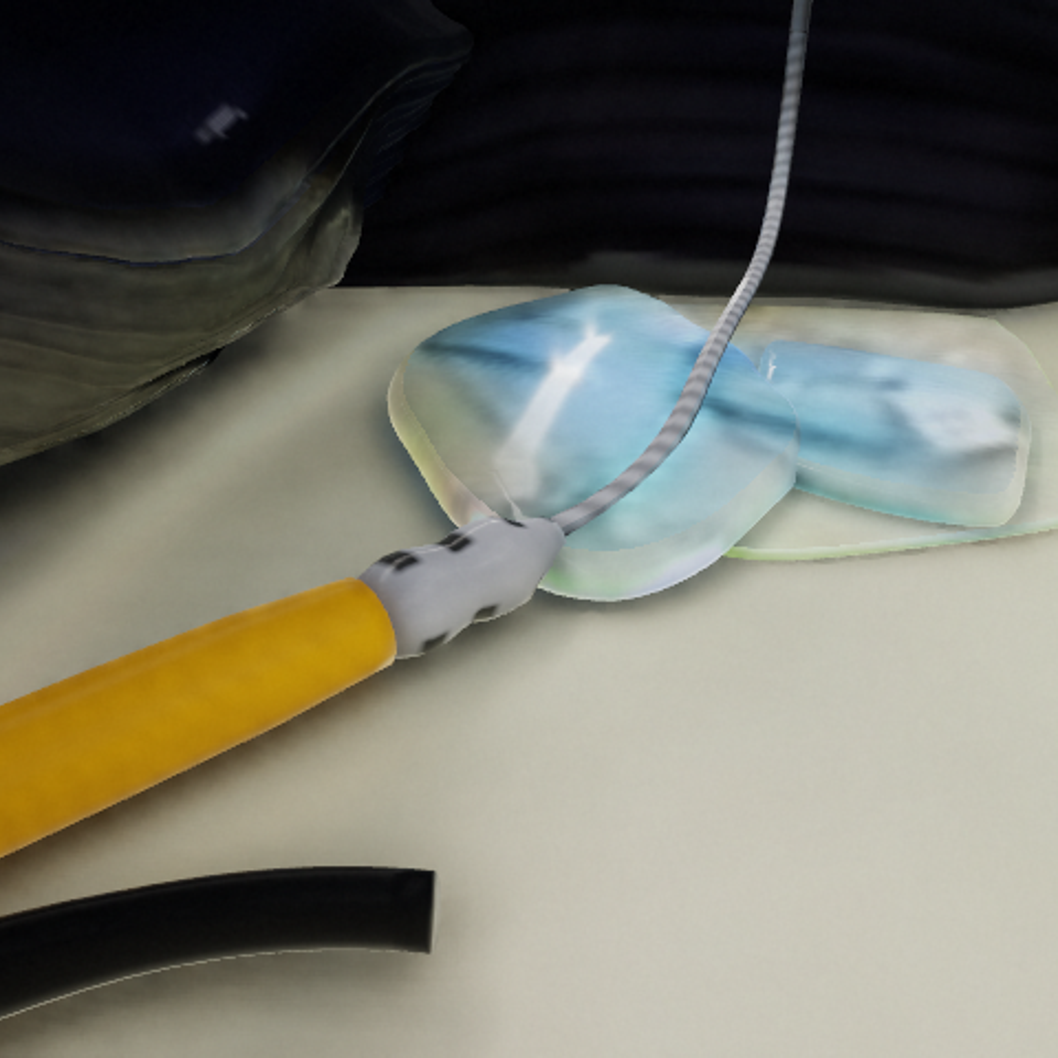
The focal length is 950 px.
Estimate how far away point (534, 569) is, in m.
0.21
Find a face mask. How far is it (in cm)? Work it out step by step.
Pixel: (865, 450)
Endpoints: (800, 419), (1026, 458)
Apparent size = √((1026 − 800)² + (458 − 419)²) = 229 px
Physical size ≈ 6.5 cm
Distance from the camera = focal length × physical size ÷ apparent size = 950 × 6.5 ÷ 229 = 27.0 cm
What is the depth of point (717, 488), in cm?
24.4
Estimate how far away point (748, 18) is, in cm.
46.6
